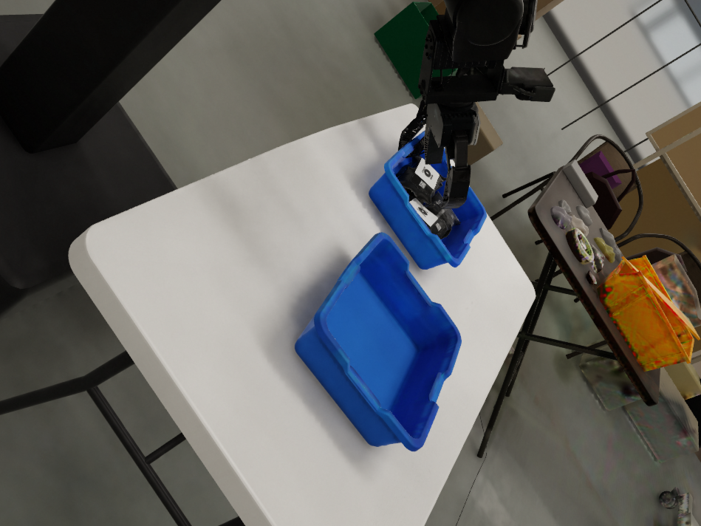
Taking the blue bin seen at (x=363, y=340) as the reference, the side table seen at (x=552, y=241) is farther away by 4 feet.
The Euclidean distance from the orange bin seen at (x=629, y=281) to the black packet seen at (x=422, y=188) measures 4 feet.
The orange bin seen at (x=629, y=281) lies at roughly 7 feet from the camera.
